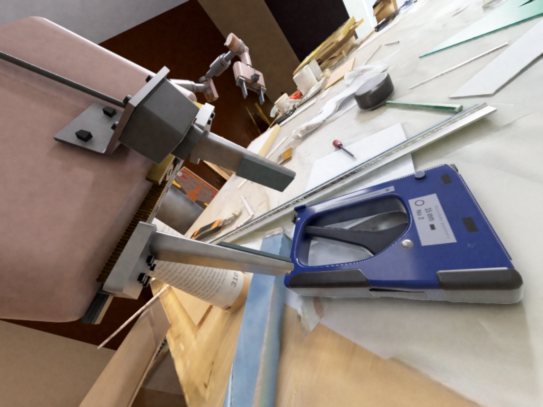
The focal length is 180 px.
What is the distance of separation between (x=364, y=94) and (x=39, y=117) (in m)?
0.45

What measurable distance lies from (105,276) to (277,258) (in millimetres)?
77

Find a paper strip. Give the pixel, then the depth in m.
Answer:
[496, 71], 0.230 m

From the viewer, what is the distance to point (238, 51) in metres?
0.87

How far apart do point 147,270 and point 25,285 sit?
0.132 feet

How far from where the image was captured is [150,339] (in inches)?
14.16

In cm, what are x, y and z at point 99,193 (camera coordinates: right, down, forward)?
(-6.8, -0.4, 7.2)

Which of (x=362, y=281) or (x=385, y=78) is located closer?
(x=362, y=281)

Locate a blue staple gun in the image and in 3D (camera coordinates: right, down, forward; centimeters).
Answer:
(446, 208), at (13.4, 0.3, 14.1)

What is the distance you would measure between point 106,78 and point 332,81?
2.659 feet

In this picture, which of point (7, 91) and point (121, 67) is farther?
point (121, 67)

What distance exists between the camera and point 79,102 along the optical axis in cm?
8.6

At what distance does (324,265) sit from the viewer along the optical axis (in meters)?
0.18

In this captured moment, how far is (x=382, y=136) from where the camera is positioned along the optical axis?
29.1 centimetres

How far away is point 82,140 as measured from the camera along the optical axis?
2.97 inches

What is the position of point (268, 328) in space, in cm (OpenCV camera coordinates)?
(-0.3, 12.4, 18.3)

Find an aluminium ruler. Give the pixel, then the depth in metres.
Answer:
(257, 222), 0.357 metres

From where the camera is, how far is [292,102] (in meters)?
0.84

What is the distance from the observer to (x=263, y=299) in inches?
8.28

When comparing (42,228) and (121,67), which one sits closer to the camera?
(42,228)
